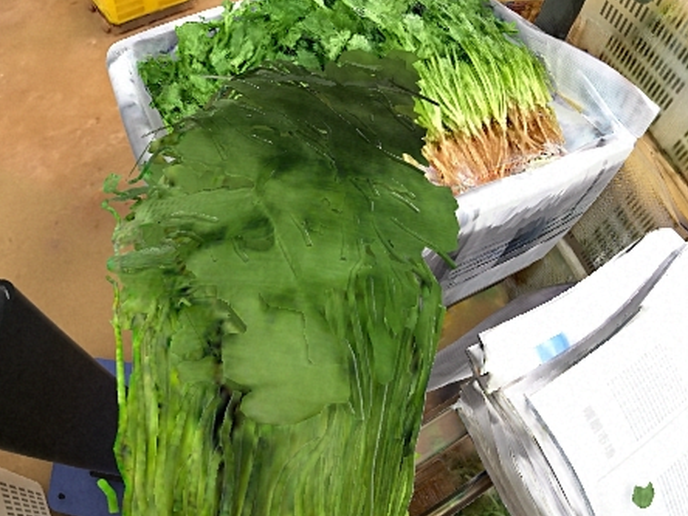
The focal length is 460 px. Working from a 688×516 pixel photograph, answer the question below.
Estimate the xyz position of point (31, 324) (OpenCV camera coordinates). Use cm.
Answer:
(-32.2, 6.4, 40.0)

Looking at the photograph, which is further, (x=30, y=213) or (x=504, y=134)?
(x=30, y=213)

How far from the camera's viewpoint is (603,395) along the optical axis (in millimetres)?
255

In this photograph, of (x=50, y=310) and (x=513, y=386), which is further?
(x=50, y=310)

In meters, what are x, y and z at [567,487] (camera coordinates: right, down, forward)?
(0.141, 0.132, 0.236)

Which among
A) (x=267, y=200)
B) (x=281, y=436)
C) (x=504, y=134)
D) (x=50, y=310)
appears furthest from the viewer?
(x=50, y=310)

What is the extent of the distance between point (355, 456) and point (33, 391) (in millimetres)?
448

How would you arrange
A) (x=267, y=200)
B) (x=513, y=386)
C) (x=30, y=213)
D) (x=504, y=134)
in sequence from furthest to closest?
(x=30, y=213) → (x=504, y=134) → (x=513, y=386) → (x=267, y=200)

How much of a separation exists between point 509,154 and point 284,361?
526mm

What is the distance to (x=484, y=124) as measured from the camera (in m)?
0.54

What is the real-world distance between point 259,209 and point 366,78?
0.471 feet

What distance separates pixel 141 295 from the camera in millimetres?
147

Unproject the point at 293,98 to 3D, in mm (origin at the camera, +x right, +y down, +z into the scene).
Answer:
(-20, -70, 193)

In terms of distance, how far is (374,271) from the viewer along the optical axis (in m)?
0.14

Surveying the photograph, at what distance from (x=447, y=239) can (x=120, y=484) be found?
1.10 meters

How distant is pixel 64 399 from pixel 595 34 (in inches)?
42.55

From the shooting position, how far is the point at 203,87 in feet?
1.50

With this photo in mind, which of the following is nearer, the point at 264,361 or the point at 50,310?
the point at 264,361

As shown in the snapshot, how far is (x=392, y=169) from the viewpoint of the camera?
17.3cm

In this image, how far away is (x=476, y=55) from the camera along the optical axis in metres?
0.54

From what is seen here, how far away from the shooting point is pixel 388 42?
0.47 meters

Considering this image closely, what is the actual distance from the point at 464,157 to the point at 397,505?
47.2 centimetres

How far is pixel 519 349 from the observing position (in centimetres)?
32.4
